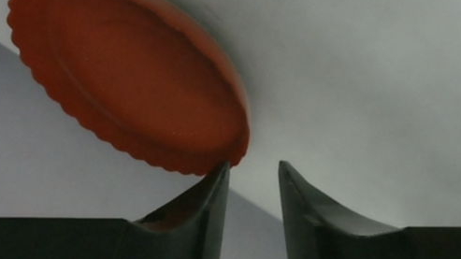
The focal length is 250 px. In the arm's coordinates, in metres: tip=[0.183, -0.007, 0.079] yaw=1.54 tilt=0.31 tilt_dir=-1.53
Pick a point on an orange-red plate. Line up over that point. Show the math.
Orange-red plate: at (149, 53)
Going straight down, the gripper lands at: (271, 106)
Gap right in the image ≈ -0.086 m
Gap up in the image ≈ 0.026 m
Image right, in the arm's axes = (cos(yaw), sin(yaw)) = (cos(1.54), sin(1.54)) = (0.031, 1.000)
Image up, in the arm's axes = (-sin(yaw), cos(yaw)) = (-1.000, 0.031)
Move = gap right × image right + gap up × image up = -0.086 × (0.031, 1.000) + 0.026 × (-1.000, 0.031) = (-0.029, -0.085) m
New position = tip + move = (0.183, -0.007) + (-0.029, -0.085) = (0.154, -0.092) m
Distance to move = √((-0.029)² + (-0.085)²) = 0.090 m
Lined up before moving (within 0.02 m)? 0.090 ≥ 0.02, so no
